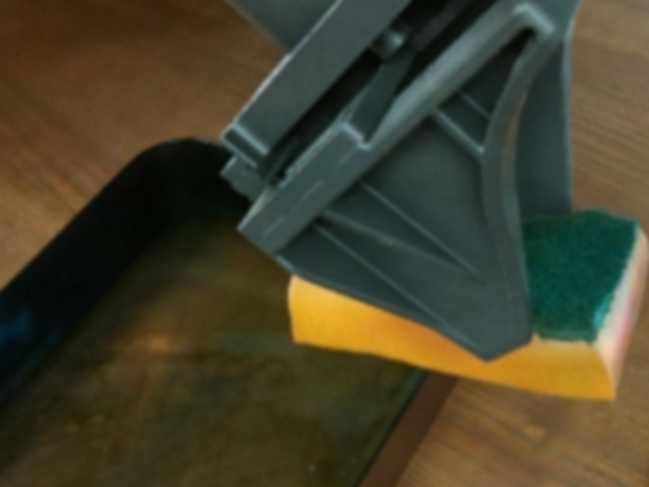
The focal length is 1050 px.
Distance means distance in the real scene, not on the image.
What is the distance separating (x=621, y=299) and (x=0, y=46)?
515mm

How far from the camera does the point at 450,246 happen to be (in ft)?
0.848

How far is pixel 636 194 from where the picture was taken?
486mm

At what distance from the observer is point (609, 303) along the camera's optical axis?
0.267 m

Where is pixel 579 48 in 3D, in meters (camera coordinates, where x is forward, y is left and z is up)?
(0.584, -0.143, 0.110)

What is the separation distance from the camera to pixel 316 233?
0.880ft

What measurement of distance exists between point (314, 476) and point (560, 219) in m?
0.147

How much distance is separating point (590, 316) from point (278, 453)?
17.3 centimetres

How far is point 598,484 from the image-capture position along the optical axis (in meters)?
0.373

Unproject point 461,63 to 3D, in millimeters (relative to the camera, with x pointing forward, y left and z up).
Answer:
(202, -26, 35)

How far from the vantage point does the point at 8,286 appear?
1.451 ft

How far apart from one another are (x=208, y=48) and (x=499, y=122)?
45.7 cm

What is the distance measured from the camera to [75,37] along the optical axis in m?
0.680

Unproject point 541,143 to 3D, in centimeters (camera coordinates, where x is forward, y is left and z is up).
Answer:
(29.3, -6.1, 2.8)

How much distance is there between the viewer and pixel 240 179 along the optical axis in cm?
25.3

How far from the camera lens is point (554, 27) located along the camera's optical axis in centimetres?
19.1
